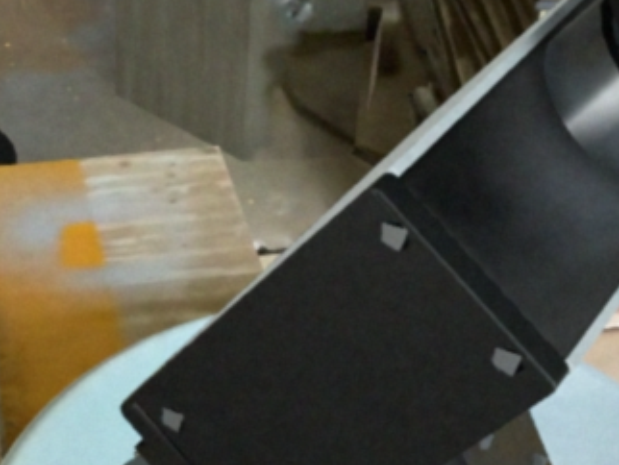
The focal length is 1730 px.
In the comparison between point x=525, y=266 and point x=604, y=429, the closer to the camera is point x=525, y=266.
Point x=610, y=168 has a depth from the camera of 31.6 cm.
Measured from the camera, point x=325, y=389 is 30.1 cm away.
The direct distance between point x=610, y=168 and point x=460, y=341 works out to 5.4 cm.
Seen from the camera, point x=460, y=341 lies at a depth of 28.2 cm.
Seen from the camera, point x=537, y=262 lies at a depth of 29.0 cm.
